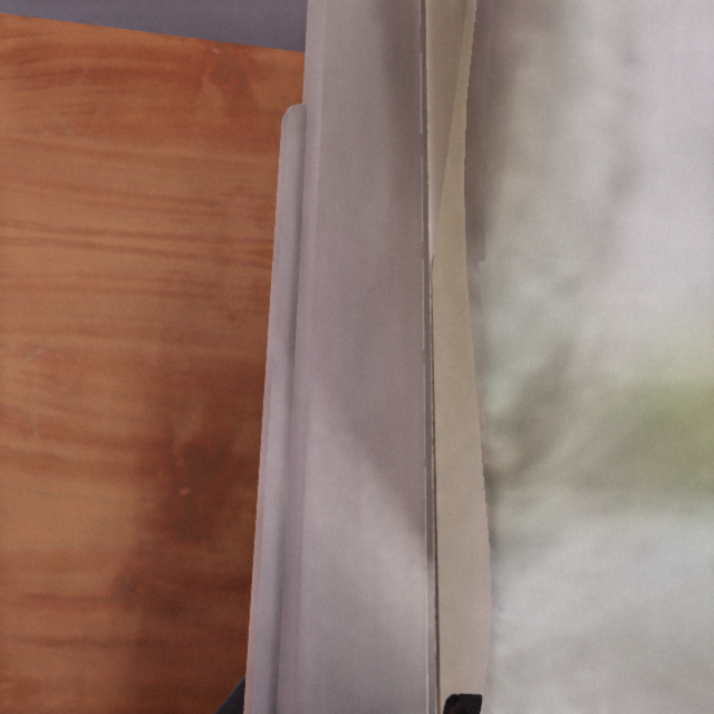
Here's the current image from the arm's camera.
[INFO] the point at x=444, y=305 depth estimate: 7.0 inches.
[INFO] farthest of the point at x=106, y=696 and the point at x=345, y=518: The point at x=106, y=696.
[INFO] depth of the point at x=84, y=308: 8.8 inches.
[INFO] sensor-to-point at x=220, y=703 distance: 7.8 inches.
